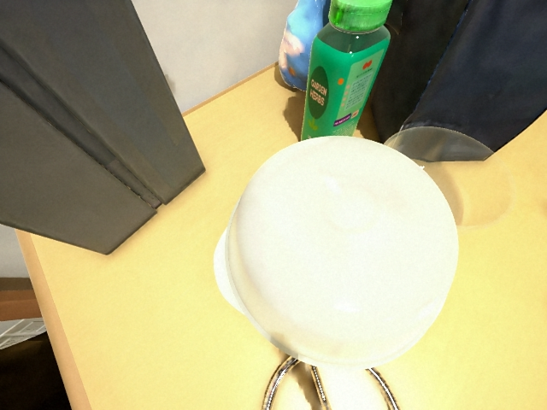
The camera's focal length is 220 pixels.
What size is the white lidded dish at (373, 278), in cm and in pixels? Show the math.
Real span ≈ 18.6 cm
Edges: (285, 353), (394, 149)
Apparent span = sqrt((394 - 285)^2 + (353 - 149)^2) = 231 px
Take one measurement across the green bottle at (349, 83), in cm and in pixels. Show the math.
Real span ≈ 8.4 cm
Edges: (307, 78), (372, 86)
Apparent span = sqrt((372 - 307)^2 + (86 - 78)^2) = 65 px
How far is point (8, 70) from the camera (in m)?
0.147
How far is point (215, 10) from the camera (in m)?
0.375
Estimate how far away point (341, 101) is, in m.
0.267
